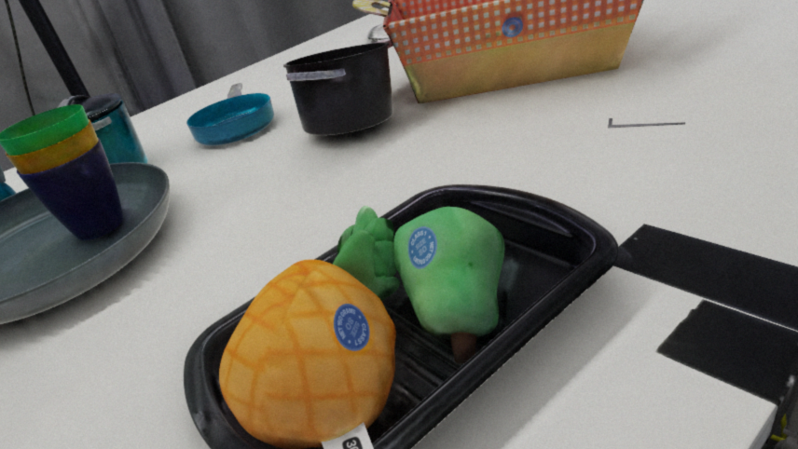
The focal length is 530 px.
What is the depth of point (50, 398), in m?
0.350
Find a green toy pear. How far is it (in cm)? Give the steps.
Position in the image: (459, 241)
Edge pixels: (430, 211), (485, 335)
Apparent span = √((485 − 430)² + (335 − 211)²) = 136 px
Real span ≈ 7.5 cm
Distance = focal length × real span / apparent span = 530 × 7.5 / 136 = 29.2 cm
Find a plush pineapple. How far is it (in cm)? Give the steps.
Position in the image: (324, 347)
Edge pixels: (222, 355), (395, 358)
Apparent span = √((395 − 222)² + (358 − 355)²) = 173 px
Real span ≈ 8.1 cm
Distance = focal length × real span / apparent span = 530 × 8.1 / 173 = 24.8 cm
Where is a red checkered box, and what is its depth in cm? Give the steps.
Position in the image: (574, 14)
Edge pixels: (394, 48), (642, 4)
Apparent span = √((642 − 394)² + (48 − 4)²) = 252 px
Real span ≈ 24.4 cm
Distance = focal length × real span / apparent span = 530 × 24.4 / 252 = 51.3 cm
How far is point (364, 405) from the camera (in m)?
0.230
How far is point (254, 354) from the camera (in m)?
0.233
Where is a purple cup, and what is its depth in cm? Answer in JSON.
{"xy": [79, 194], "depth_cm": 48.7}
